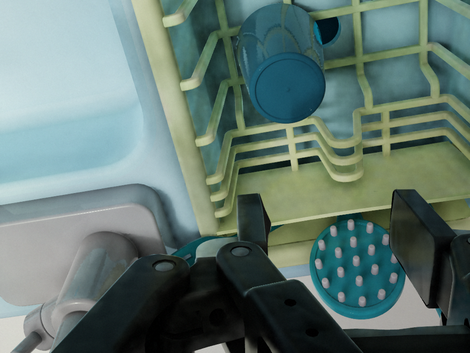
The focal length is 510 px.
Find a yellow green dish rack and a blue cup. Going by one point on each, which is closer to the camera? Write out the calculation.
Yellow green dish rack: pixel (296, 189), depth: about 24.8 cm
Blue cup: pixel (292, 89), depth: about 20.4 cm
Compare the depths: 20.4 < 24.8
Answer: blue cup
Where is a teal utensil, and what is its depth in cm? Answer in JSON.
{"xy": [341, 276], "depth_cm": 21.7}
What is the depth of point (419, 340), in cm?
9.6
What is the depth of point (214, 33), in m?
0.242
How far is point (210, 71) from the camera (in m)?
0.258
